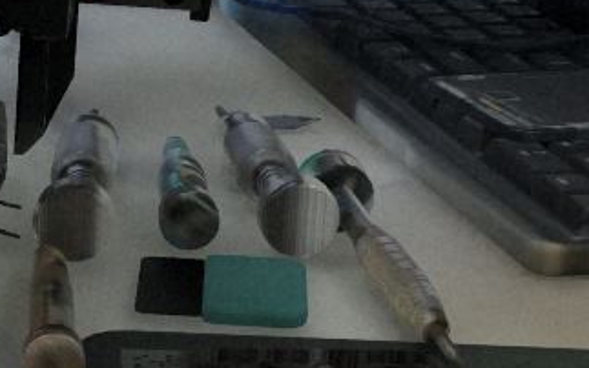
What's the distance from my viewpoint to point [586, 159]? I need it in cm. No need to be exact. 76 cm
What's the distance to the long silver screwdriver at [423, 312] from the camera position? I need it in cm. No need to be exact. 65 cm
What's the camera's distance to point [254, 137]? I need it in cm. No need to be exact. 76 cm
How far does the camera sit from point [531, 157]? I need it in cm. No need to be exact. 76 cm
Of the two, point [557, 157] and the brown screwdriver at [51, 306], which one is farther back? point [557, 157]
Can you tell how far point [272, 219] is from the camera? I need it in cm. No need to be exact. 71 cm
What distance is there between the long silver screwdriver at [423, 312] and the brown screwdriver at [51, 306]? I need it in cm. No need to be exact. 10 cm
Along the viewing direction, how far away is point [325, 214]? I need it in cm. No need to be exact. 71 cm
